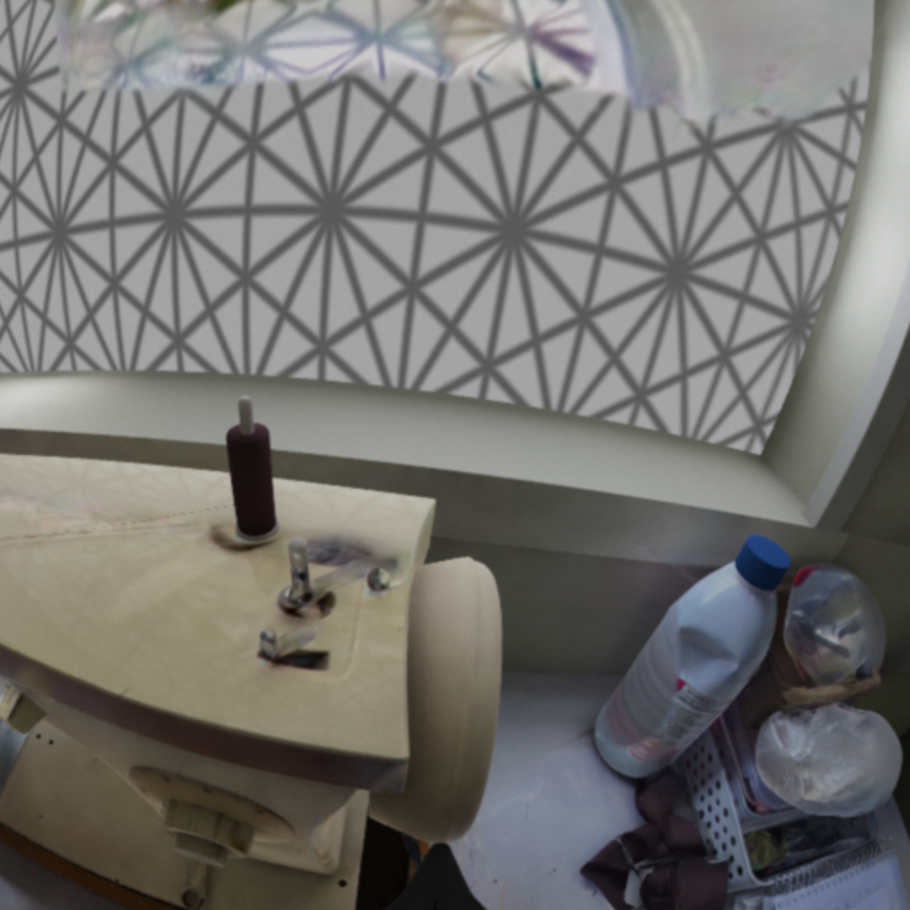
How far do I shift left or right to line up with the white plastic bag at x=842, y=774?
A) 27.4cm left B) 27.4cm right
B)
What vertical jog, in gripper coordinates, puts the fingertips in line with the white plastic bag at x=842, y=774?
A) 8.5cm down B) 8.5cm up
A)
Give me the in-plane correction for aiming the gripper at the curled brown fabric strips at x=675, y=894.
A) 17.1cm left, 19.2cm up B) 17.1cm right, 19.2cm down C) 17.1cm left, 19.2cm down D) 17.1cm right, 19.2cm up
B)
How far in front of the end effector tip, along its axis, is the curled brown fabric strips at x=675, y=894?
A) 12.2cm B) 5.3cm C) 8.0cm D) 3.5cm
A)
